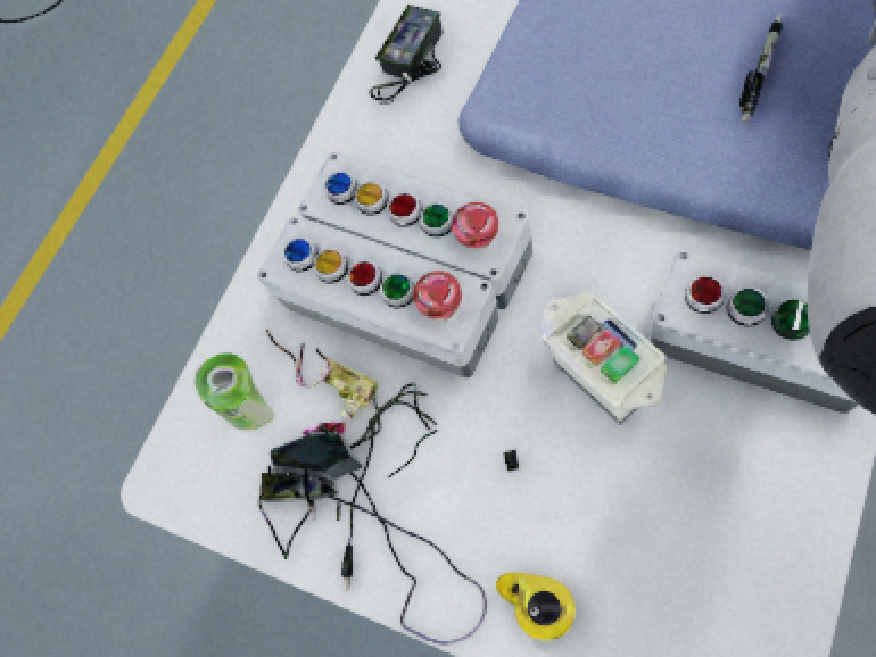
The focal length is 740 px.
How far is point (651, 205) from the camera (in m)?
0.674
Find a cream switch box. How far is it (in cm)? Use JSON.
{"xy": [610, 342], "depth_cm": 57.3}
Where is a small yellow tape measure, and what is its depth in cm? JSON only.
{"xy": [554, 610], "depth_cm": 56.2}
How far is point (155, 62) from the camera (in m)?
1.951
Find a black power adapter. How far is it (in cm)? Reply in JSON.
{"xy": [294, 455], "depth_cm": 62.6}
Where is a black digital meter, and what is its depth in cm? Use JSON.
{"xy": [397, 51], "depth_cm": 77.6}
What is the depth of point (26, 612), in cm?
146.5
